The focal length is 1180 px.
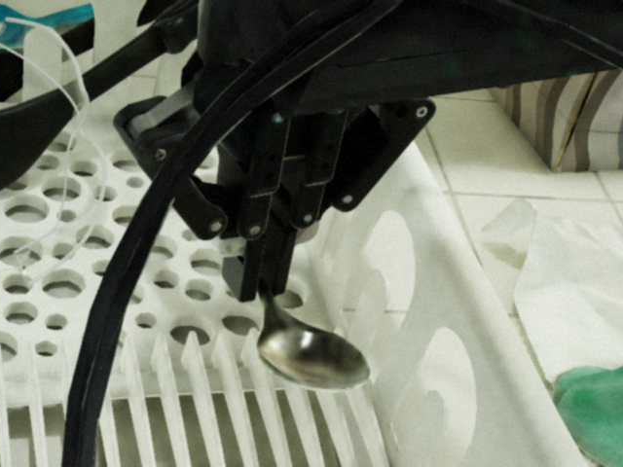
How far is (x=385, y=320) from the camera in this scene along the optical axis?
643 millimetres

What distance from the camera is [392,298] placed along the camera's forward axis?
65.8 cm

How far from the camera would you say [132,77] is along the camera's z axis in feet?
2.57

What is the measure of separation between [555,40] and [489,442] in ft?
0.59

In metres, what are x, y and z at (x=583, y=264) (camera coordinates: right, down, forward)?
(0.159, 0.018, 0.690)

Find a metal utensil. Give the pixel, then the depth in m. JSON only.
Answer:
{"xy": [296, 364], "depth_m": 0.481}

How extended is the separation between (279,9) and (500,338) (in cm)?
20.4

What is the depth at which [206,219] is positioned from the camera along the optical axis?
45.2cm

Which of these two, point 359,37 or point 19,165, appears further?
point 19,165

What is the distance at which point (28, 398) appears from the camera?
525 millimetres

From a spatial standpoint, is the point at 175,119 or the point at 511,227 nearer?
the point at 175,119

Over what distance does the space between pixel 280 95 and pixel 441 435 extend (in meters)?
0.23

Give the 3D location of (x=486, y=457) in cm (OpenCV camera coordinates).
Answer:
(6.9, 8.9, 46.5)

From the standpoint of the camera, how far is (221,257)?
0.64 metres

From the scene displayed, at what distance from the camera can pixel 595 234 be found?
72.6 centimetres

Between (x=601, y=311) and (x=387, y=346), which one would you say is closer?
(x=387, y=346)

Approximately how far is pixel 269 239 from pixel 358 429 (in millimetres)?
131

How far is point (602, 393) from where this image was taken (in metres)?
0.59
